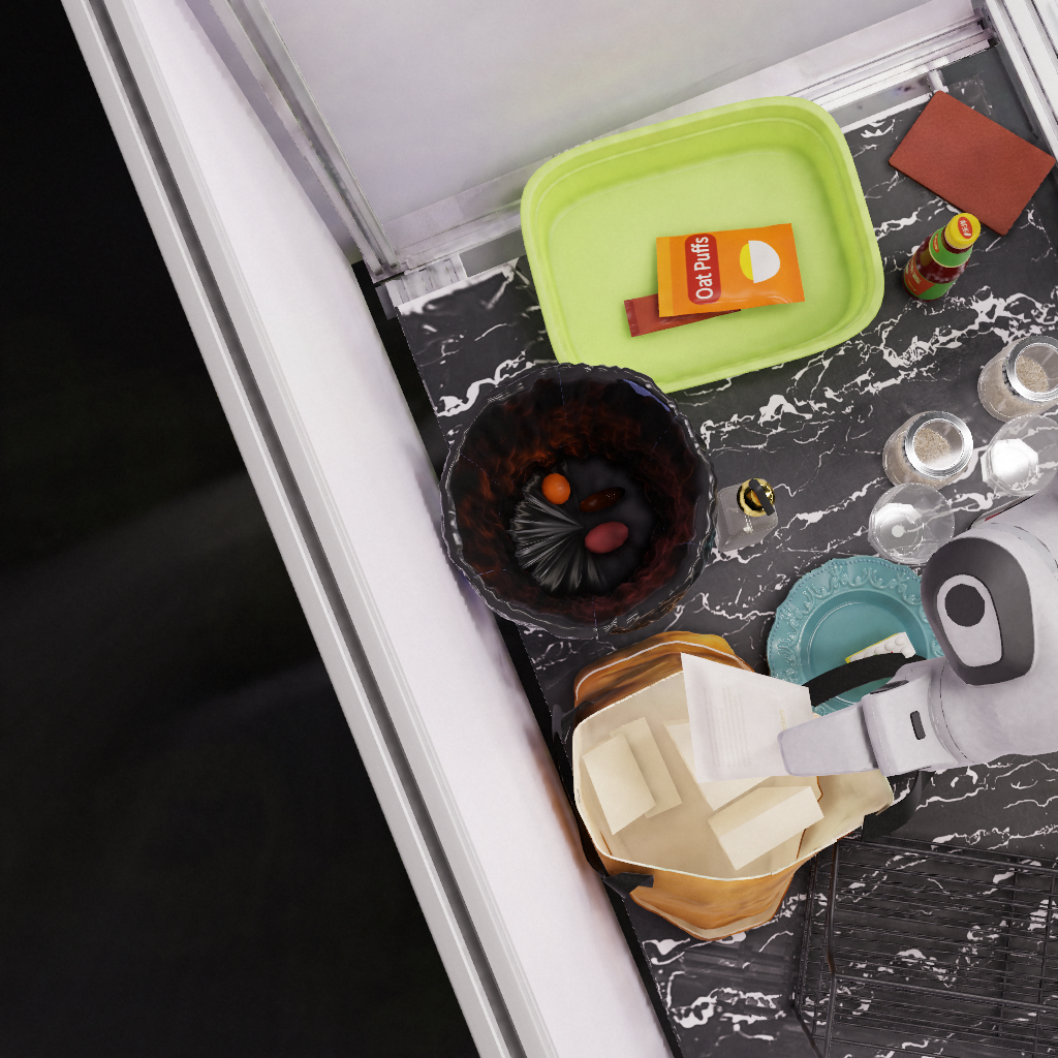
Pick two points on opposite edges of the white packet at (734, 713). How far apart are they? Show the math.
True span ~ 10.6 cm
Edge pixels: (689, 718), (811, 707)
Span in the image = sqrt((811 - 689)**2 + (718 - 707)**2) = 122 px
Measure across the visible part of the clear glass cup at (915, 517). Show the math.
True span ~ 8.9 cm
Edge pixels: (878, 553), (941, 493)
Span in the image = sqrt((941 - 878)**2 + (553 - 493)**2) = 87 px
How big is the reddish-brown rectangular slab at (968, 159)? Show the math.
True span ~ 15.1 cm
Edge pixels: (913, 124), (1029, 198)
Span in the image = sqrt((1029 - 913)**2 + (198 - 124)**2) = 138 px
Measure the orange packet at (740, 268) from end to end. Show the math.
True span ~ 15.3 cm
Edge pixels: (658, 277), (798, 262)
Span in the image = sqrt((798 - 658)**2 + (277 - 262)**2) = 141 px
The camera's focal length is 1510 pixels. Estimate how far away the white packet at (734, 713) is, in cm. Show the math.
Distance = focal length * true span / span in the image = 1510 * 10.6 / 122 = 131.2 cm
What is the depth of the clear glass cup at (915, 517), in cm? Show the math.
Distance = focal length * true span / span in the image = 1510 * 8.9 / 87 = 154.5 cm
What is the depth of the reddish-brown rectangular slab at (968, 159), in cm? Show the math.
Distance = focal length * true span / span in the image = 1510 * 15.1 / 138 = 165.2 cm
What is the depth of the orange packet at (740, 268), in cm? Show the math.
Distance = focal length * true span / span in the image = 1510 * 15.3 / 141 = 163.9 cm
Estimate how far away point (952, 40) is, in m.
1.708
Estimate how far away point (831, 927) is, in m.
1.413
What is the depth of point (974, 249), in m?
1.661
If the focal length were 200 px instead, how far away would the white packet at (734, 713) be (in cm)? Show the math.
Distance = focal length * true span / span in the image = 200 * 10.6 / 122 = 17.4 cm
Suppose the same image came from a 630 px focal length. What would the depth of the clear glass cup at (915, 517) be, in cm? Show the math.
Distance = focal length * true span / span in the image = 630 * 8.9 / 87 = 64.4 cm
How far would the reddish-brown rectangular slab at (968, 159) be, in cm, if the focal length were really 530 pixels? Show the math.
Distance = focal length * true span / span in the image = 530 * 15.1 / 138 = 58.0 cm
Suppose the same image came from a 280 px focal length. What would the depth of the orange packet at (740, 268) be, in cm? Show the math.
Distance = focal length * true span / span in the image = 280 * 15.3 / 141 = 30.4 cm
